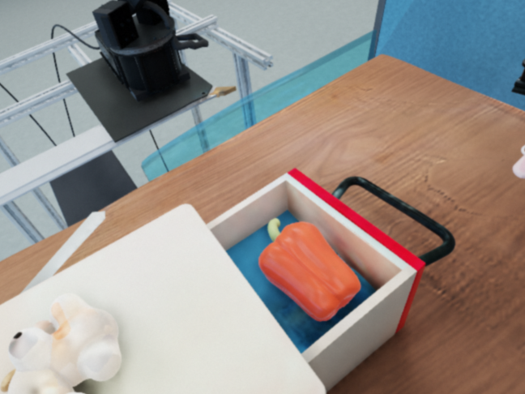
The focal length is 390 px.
Tip to tip, the bell pepper near column 313, row 271 measures about 7.0 cm.
A grasp on the bell pepper near column 313, row 271 requires a jaw opening of about 4.5 cm.
In camera coordinates, the drawer near column 353, row 344 has a depth of 23.9 cm.
In this image, the depth of the bell pepper near column 313, row 271 is roughly 23.7 cm.
The drawer near column 353, row 344 and the bell pepper near column 313, row 271 are 5.2 cm apart.
